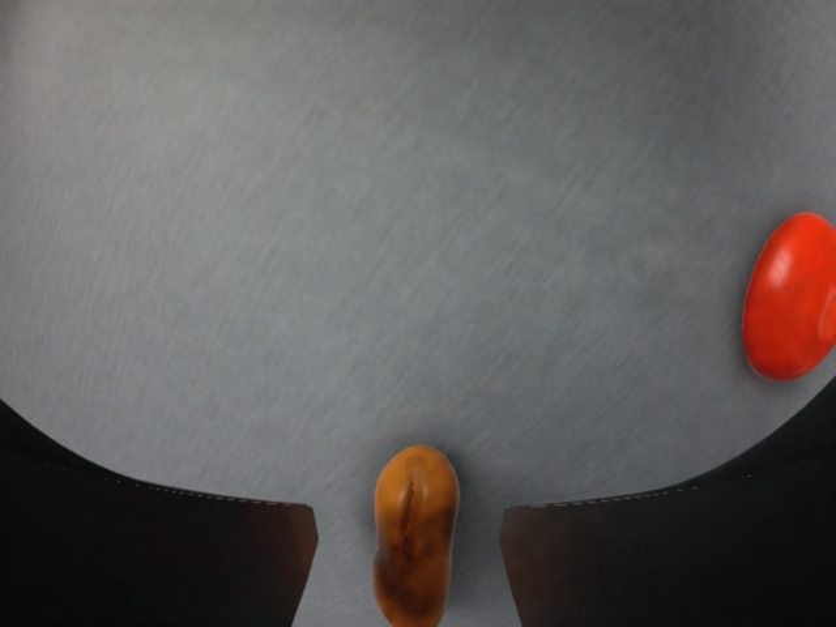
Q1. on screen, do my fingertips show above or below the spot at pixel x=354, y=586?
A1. above

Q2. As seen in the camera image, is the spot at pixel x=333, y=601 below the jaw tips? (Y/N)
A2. Y

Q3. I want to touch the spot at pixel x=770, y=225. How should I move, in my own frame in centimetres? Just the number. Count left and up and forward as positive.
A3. [-9.9, 7.3, 1.2]

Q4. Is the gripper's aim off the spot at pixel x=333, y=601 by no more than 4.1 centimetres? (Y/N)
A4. N

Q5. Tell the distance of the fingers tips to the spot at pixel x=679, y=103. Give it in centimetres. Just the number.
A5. 11.6

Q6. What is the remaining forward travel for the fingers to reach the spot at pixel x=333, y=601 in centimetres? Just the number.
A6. 2.2

